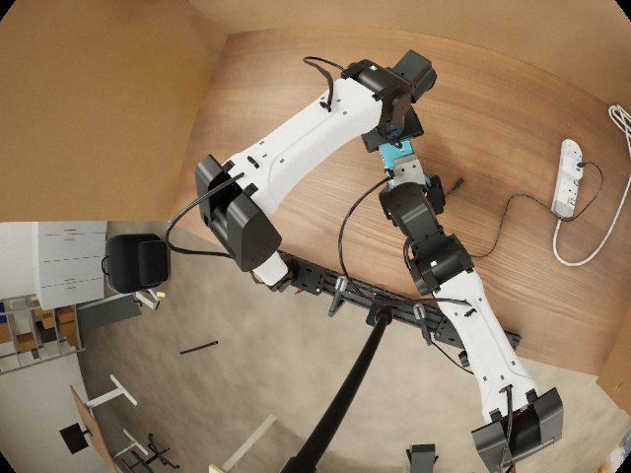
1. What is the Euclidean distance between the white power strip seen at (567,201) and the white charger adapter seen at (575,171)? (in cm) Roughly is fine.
I get 8 centimeters.
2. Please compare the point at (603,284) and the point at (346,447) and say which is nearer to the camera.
The point at (603,284), I think.
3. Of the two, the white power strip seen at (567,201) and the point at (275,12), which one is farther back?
The point at (275,12) sits farther back.
